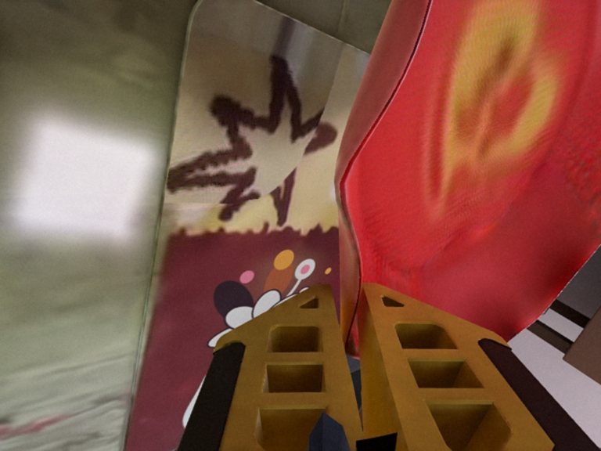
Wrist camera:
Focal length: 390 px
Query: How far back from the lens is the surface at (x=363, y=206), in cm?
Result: 13.2 cm
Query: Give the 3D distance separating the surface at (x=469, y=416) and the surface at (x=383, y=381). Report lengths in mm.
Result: 15 mm
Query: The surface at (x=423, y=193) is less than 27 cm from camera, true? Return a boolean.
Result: true
